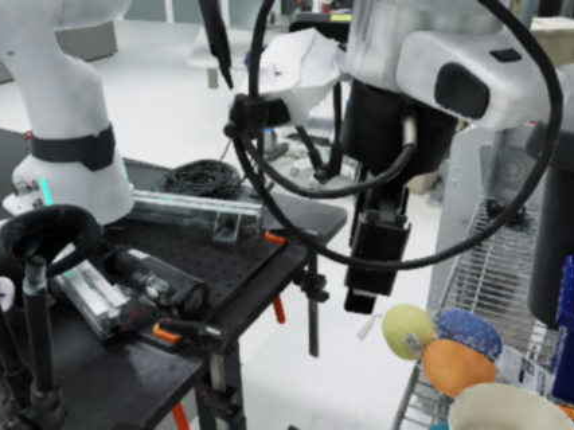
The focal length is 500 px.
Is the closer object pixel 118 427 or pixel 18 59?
pixel 118 427

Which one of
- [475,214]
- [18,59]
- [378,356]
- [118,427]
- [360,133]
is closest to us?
[360,133]

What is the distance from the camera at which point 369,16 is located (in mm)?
283

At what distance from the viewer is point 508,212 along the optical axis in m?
0.252

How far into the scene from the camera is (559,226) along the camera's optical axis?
0.630 metres

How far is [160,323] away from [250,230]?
10.35 inches

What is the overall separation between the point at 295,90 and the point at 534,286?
583 mm

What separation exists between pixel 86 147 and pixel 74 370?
315mm

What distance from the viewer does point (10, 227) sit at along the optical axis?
562 mm

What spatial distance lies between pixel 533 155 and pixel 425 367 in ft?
0.926

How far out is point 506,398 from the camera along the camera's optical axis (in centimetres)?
54.3

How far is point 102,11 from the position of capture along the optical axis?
69.2cm

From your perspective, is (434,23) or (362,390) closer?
(434,23)

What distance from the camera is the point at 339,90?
844mm

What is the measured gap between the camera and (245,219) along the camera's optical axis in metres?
0.829

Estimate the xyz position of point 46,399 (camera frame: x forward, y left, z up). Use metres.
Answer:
(0.427, 0.207, -0.159)

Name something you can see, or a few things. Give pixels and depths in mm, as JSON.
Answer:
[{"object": "black cylinder", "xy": [135, 265], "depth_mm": 701}]

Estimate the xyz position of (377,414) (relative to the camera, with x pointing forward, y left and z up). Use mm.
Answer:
(1463, -263, -583)
